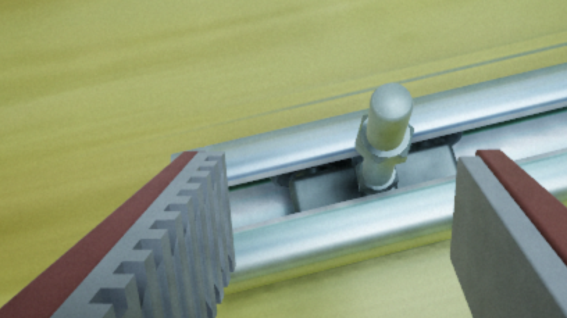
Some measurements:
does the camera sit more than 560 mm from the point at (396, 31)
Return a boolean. false
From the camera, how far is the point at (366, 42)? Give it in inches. Looks like 9.0 in.
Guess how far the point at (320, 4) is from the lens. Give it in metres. Around 0.238 m.
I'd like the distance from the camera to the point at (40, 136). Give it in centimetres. Looks like 23.3 cm.
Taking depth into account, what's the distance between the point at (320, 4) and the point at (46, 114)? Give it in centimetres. Looks like 14.4 cm.
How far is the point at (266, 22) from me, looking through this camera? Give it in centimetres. Estimated at 23.8 cm.
